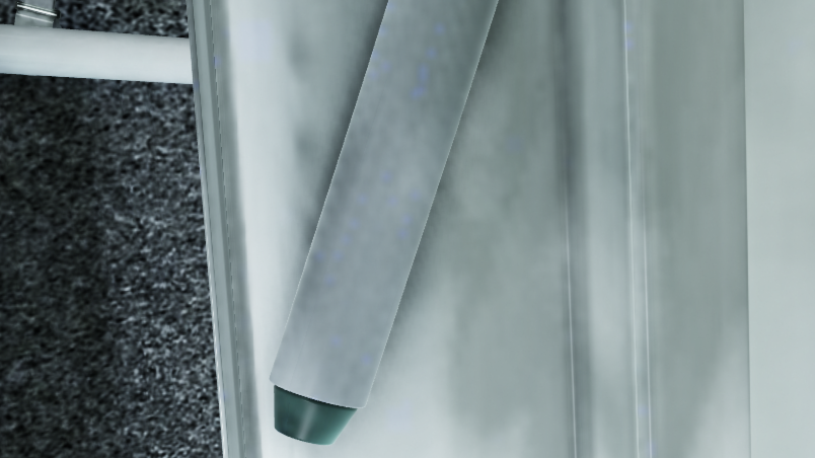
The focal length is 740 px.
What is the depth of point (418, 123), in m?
0.127
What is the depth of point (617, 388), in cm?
14.8
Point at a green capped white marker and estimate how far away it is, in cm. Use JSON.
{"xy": [445, 48], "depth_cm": 12.8}
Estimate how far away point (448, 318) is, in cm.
15.2
